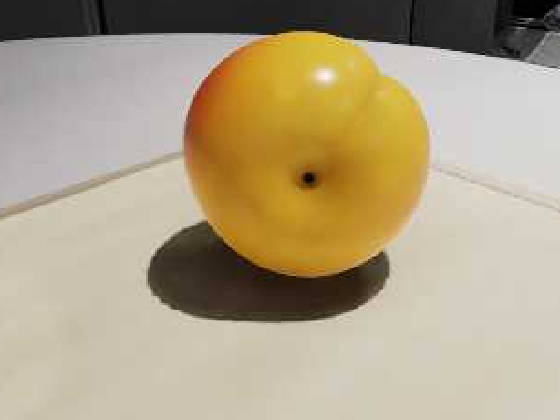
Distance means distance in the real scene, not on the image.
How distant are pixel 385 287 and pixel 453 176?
0.076 m

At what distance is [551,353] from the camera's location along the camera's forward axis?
125 mm

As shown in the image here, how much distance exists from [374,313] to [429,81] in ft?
1.354

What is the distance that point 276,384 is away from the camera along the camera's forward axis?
0.121 meters

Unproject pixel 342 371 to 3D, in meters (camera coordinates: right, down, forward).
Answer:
(0.014, 0.033, 0.123)

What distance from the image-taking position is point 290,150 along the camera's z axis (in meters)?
0.120

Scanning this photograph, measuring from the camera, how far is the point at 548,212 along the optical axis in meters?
0.180

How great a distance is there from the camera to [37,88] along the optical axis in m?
0.499

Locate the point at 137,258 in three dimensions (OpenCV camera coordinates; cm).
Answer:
(-3.8, 1.2, 16.4)

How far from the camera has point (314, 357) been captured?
127mm

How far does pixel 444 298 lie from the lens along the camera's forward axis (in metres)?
0.143

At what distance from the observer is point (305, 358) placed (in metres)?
0.127

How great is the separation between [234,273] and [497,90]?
40.2cm
